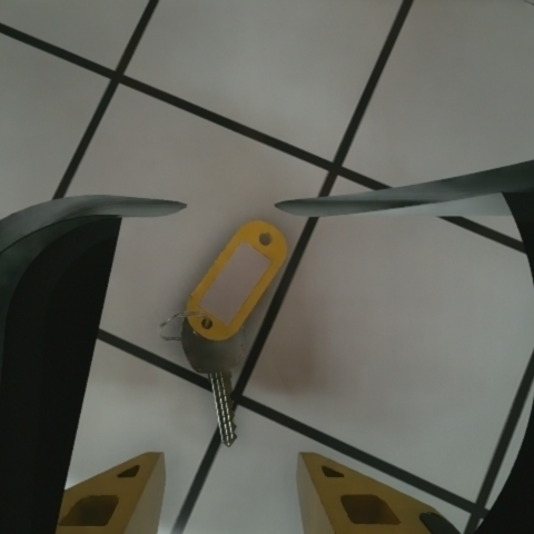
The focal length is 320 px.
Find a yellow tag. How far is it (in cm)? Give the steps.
Position in the image: (247, 255)
Endpoints: (200, 334), (272, 226)
Size in pixels = sqrt((272 - 200)**2 + (334 - 226)**2) = 130 px
Real size ~ 5.0 cm
Distance from the camera = focal length * real size / size in pixels = 320 * 5.0 / 130 = 12.3 cm
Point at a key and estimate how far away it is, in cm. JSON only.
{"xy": [203, 350], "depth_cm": 12.0}
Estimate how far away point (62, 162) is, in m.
0.13
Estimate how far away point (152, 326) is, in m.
0.13
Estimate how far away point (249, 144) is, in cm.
13.1
